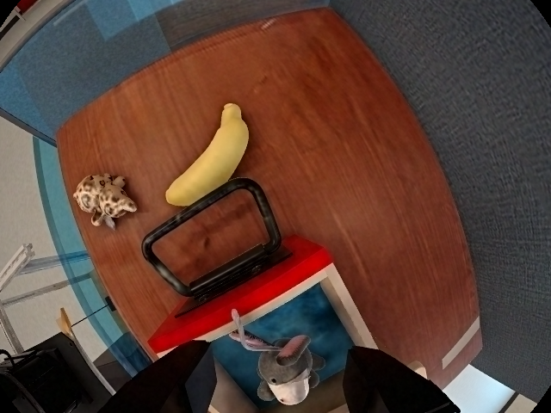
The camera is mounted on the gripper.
Operator: What's the depth of the grey plush toy near (x=291, y=362) in this frame?
Robot: 8.4 centimeters
Operator: What's the depth of the spot at (x=340, y=189) in this frame?
Robot: 20.3 centimeters
Operator: What's the depth of the drawer near (x=257, y=280) in this frame?
Robot: 12.0 centimeters
Operator: What's the depth of the yellow banana near (x=229, y=157) in this frame?
Robot: 16.7 centimeters
